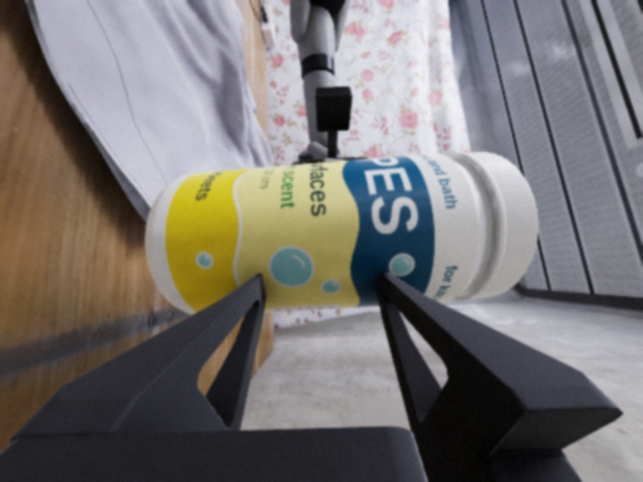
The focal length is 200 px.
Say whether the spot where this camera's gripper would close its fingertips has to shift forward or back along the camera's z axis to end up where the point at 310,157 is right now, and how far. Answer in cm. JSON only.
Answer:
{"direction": "forward", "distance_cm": 22.0}

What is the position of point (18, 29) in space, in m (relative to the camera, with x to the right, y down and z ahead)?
(-0.233, -0.162, 0.153)

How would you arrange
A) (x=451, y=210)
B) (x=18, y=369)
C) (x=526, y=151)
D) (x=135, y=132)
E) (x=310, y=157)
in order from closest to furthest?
(x=451, y=210), (x=18, y=369), (x=135, y=132), (x=310, y=157), (x=526, y=151)

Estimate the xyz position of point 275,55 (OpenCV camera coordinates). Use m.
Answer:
(-0.214, -0.867, 0.931)

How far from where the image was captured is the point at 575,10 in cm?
102.2

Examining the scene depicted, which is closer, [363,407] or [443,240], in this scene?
[443,240]

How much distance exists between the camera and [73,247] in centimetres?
17.6

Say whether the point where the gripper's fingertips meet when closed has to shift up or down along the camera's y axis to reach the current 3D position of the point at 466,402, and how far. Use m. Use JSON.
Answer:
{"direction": "down", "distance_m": 0.017}

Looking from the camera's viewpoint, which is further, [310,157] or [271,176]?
[310,157]

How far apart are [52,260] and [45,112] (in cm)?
12.3

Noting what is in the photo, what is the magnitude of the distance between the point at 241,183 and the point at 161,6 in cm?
35.4

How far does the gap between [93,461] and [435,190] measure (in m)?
0.136

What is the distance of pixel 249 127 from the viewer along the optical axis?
51.7 cm

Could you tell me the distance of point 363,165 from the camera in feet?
0.399

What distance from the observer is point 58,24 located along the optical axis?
0.155 m

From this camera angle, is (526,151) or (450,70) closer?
(450,70)

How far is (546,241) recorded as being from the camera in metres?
1.233

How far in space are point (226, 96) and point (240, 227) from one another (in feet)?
1.461

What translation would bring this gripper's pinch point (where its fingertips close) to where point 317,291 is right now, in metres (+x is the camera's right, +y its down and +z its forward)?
(-0.002, 0.007, 0.000)

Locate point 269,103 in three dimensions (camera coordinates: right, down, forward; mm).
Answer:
(-235, -619, 896)

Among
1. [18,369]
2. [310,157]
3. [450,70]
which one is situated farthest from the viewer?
[450,70]

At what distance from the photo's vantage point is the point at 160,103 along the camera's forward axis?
0.792 feet

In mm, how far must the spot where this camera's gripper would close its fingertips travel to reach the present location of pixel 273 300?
32

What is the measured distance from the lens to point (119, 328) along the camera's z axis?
8.25 inches

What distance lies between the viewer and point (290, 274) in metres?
0.109

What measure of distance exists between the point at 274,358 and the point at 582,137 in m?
1.805

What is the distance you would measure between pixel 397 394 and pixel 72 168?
1.993 ft
